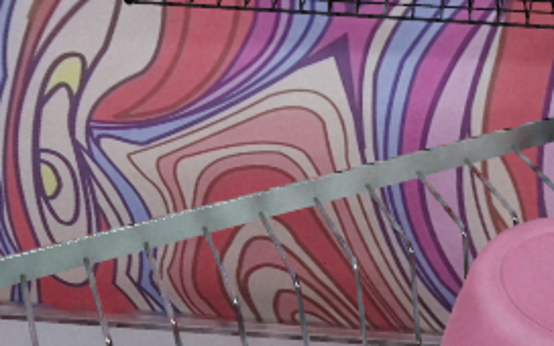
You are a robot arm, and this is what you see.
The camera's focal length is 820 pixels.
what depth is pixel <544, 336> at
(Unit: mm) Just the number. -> 196
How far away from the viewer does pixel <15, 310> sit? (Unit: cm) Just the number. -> 78
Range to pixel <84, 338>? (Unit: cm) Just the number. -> 72
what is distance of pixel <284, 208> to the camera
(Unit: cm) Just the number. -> 34
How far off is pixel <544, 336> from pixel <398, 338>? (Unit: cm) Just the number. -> 53
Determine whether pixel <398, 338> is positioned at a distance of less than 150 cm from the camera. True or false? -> True
